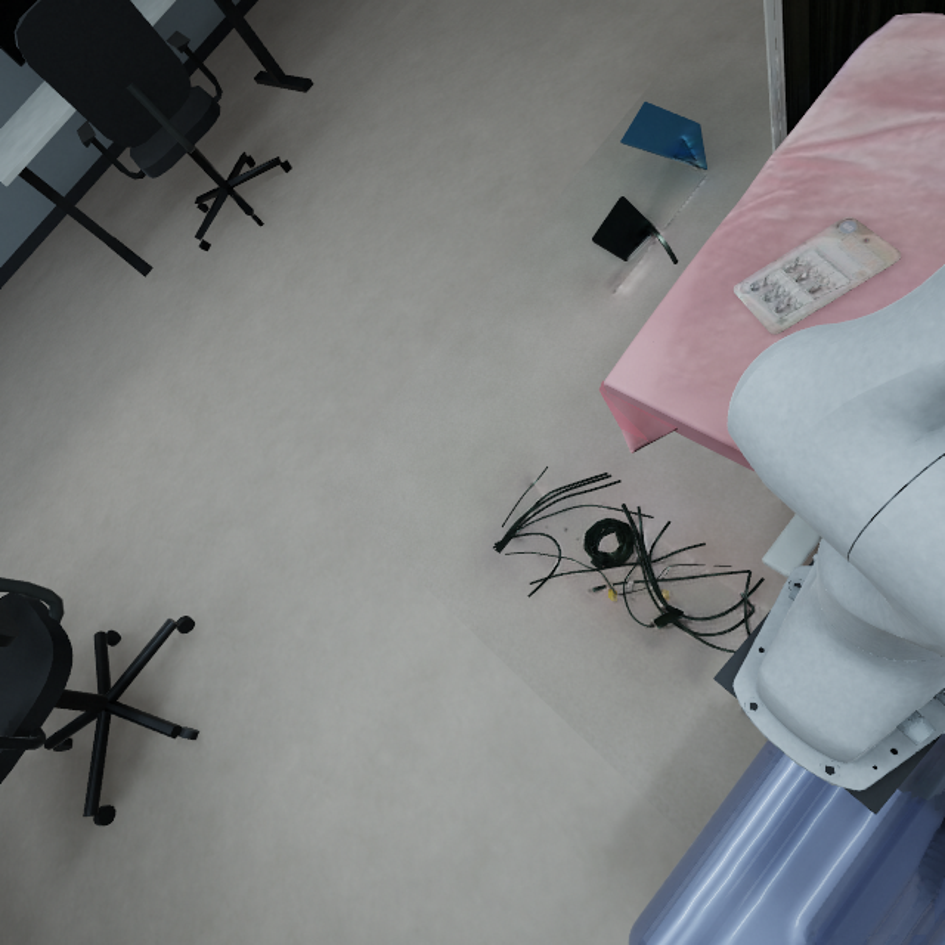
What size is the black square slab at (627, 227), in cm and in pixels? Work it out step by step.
Real size ≈ 16.7 cm
Opposite edges: (611, 252), (639, 211)
Size in the image = √((639 - 611)² + (252 - 211)²) = 50 px
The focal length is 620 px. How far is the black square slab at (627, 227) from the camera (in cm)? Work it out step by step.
Depth = focal length · real size / size in the image = 620 · 16.7 / 50 = 207.1 cm
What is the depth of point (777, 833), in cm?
85.4
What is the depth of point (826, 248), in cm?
81.7
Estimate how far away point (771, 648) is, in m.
0.583
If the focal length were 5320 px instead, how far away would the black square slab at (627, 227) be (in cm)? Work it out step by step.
Depth = focal length · real size / size in the image = 5320 · 16.7 / 50 = 1776.9 cm
